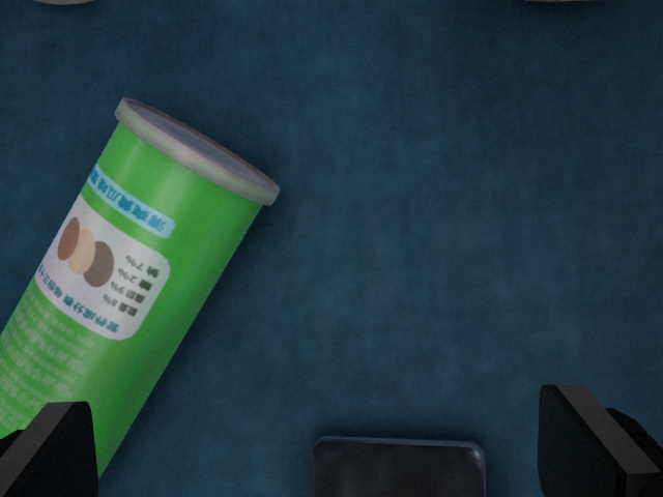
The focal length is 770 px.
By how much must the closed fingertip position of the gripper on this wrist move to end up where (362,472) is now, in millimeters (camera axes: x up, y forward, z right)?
(-55, 157, 15)

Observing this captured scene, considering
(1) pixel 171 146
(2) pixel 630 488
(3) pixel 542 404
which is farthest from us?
(1) pixel 171 146

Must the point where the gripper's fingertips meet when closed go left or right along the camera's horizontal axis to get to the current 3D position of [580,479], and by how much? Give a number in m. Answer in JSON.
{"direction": "right", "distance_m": 0.043}

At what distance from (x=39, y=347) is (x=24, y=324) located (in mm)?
12

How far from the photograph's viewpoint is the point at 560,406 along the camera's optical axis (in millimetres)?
133

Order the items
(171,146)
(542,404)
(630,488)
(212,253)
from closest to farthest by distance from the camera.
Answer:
(630,488) → (542,404) → (171,146) → (212,253)

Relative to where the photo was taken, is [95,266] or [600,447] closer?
[600,447]

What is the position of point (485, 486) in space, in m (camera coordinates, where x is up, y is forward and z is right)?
(-0.093, 0.300, 0.060)

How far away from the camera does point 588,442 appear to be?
12.0cm

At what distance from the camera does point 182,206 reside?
0.280 metres

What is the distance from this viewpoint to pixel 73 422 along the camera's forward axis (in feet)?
0.440

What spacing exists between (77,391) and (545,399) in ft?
0.665

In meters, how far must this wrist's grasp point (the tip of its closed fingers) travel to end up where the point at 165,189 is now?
0.149

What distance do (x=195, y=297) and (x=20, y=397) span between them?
0.075 meters

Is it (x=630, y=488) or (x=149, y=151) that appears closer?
(x=630, y=488)

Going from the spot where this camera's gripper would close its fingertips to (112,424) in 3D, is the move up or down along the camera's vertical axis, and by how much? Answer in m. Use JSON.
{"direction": "down", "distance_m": 0.034}

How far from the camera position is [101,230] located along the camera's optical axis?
28.3cm

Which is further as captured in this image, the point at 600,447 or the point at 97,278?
the point at 97,278

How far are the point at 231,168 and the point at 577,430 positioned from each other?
0.198 meters

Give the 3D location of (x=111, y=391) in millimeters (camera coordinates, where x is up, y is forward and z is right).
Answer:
(-55, 296, -85)

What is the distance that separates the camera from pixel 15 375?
0.292 m

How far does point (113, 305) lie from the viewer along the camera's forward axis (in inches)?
11.20

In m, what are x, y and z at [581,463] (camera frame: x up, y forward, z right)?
(-0.035, 0.123, 0.040)

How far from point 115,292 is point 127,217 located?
0.093ft

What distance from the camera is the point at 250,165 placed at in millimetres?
336

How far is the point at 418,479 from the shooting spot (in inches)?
11.92
